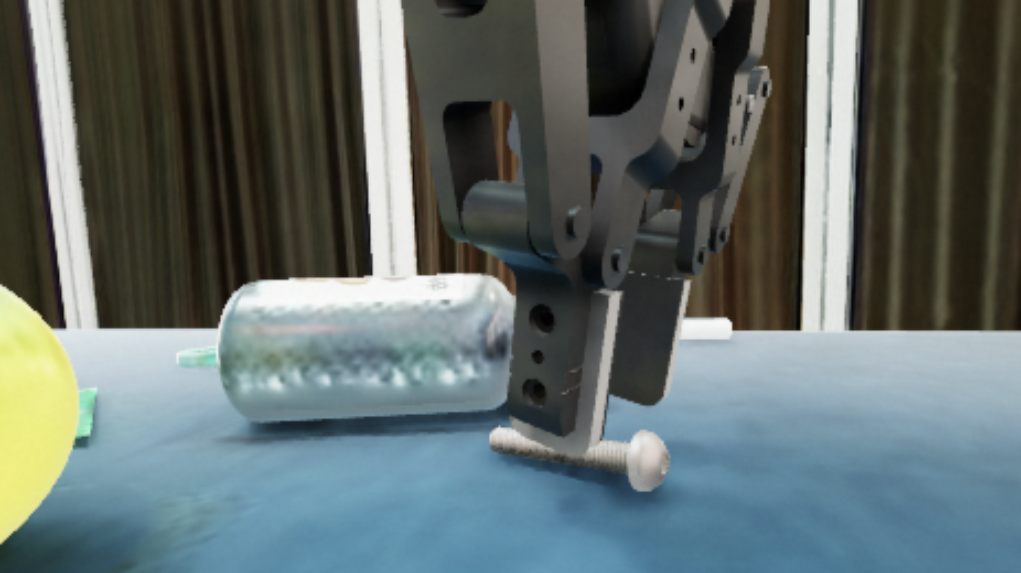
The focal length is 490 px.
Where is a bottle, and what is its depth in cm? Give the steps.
Pixel: (442, 362)
Edge pixels: (363, 277), (370, 416)
Apparent size = √((370 - 363)² + (416 - 277)²) = 139 px
Physical size ≈ 5.3 cm
Distance from the camera = focal length × physical size / apparent size = 490 × 5.3 / 139 = 18.7 cm
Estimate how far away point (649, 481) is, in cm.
11.9
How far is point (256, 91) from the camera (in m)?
0.68
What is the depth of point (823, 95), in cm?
57.2
